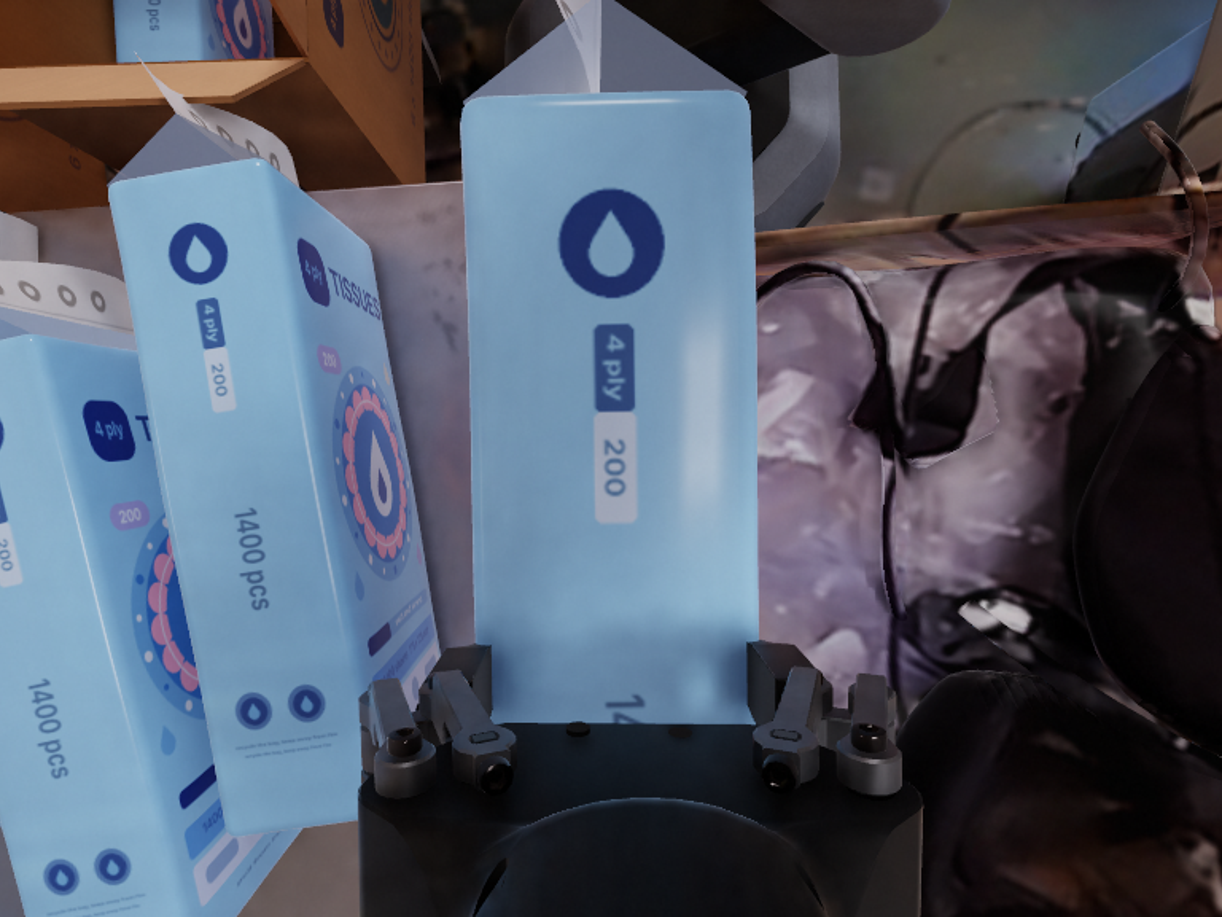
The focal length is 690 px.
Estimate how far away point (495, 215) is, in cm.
19.4
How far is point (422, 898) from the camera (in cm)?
10.0
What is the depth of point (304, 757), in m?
0.347
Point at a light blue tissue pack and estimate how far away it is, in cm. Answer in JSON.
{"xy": [635, 258], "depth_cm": 19.3}
